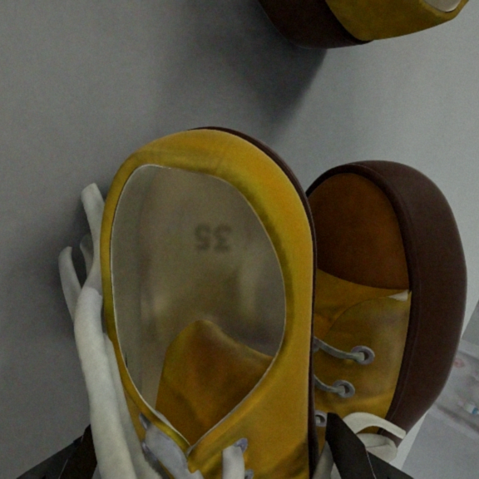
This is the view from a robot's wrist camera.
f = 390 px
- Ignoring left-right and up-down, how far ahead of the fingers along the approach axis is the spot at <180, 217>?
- 2.3 centimeters
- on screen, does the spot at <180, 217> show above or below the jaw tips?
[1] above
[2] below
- 1
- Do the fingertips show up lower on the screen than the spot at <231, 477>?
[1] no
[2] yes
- 1
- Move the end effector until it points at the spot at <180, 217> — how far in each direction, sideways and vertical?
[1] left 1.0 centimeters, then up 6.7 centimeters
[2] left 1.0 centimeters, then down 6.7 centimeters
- 1
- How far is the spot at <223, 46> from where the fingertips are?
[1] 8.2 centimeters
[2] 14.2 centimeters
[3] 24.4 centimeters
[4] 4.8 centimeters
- 2
